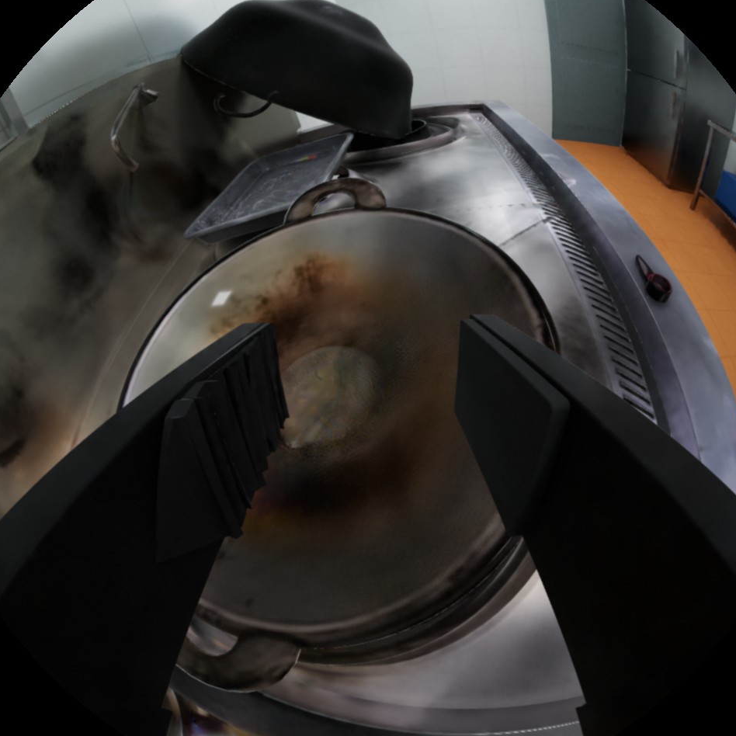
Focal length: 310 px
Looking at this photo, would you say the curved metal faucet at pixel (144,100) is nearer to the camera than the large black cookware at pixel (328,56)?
Yes

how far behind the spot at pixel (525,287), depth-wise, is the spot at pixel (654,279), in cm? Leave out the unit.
3.2

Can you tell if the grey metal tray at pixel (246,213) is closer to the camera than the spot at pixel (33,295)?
No

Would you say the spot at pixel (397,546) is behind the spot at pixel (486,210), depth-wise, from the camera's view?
No

